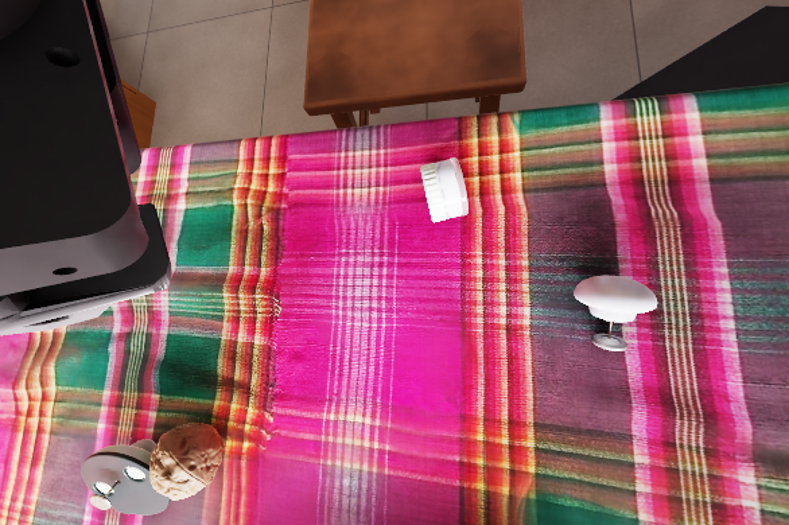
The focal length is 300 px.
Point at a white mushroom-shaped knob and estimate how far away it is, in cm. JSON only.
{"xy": [621, 304], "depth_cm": 11.4}
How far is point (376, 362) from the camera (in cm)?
15.5
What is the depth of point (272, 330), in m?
0.170
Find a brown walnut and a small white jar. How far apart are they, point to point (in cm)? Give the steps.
Brown walnut: pixel (181, 452), depth ≈ 14.0 cm
Small white jar: pixel (453, 201), depth ≈ 13.5 cm
Difference across the image ≈ 17.0 cm
Depth difference = 14.0 - 13.5 = 0.5 cm
Total distance = √(difference across the image² + depth difference²) = √(17.0² + 0.5²) = 17.0 cm
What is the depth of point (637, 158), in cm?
14.5
